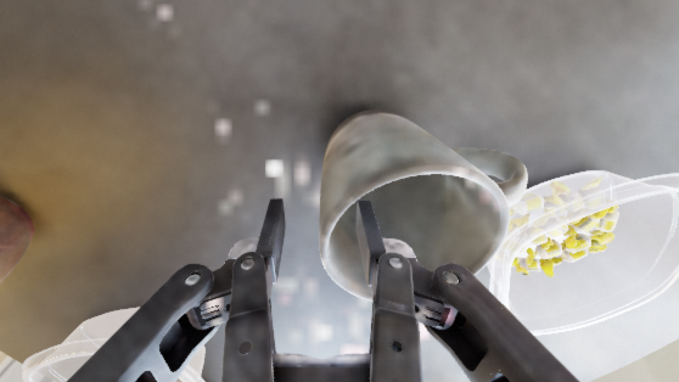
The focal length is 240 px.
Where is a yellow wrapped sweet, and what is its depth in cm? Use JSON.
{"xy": [605, 223], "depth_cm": 24.3}
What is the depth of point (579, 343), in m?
0.393
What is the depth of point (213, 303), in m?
0.085
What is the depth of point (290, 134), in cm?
20.0
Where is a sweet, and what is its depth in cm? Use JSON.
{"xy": [551, 251], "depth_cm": 26.1}
